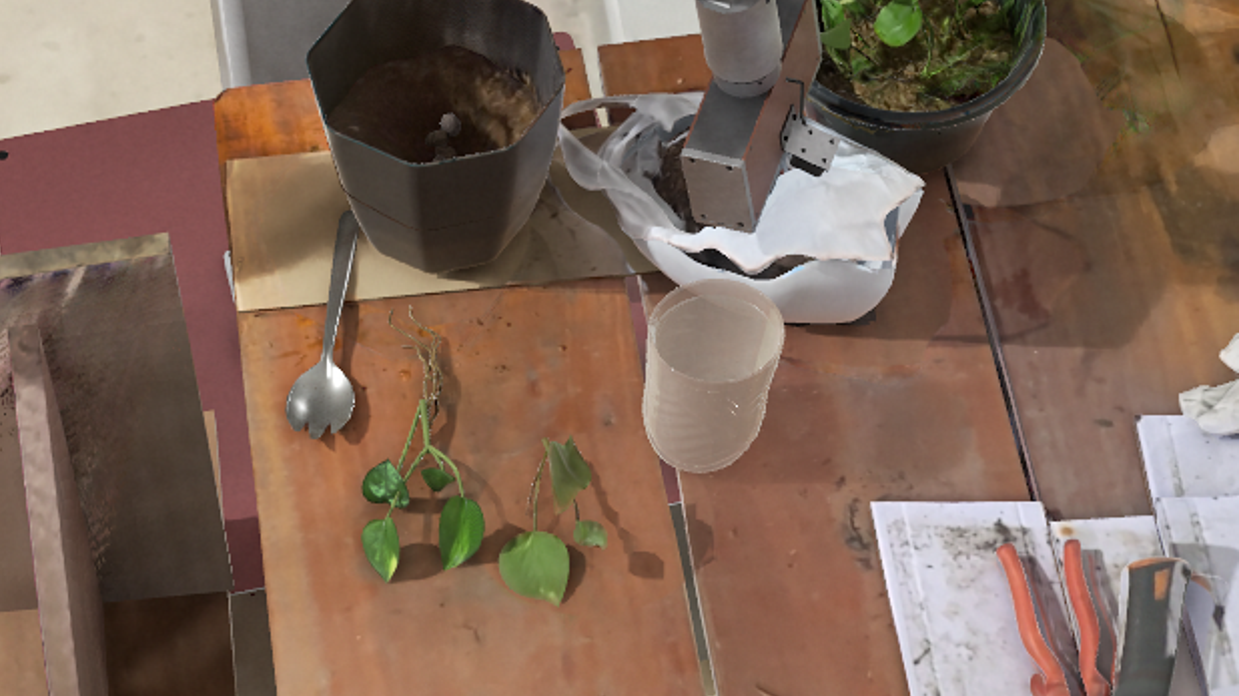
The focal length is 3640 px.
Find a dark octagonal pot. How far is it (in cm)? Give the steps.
Location: (367, 79)
Opposite edges: (331, 153), (564, 86)
Span in the image = √((564 − 331)² + (153 − 86)²) = 242 px
Physical span ≈ 16.9 cm
Distance = focal length × physical span / span in the image = 3640 × 16.9 / 242 = 254.2 cm
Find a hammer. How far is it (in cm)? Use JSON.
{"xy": [1145, 676], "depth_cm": 238.1}
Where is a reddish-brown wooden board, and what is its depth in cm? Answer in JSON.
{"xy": [81, 684], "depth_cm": 268.3}
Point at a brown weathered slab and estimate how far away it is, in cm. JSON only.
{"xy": [131, 283], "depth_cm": 265.3}
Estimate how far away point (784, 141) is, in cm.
249.5
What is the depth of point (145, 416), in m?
2.770
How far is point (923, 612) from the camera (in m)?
2.451
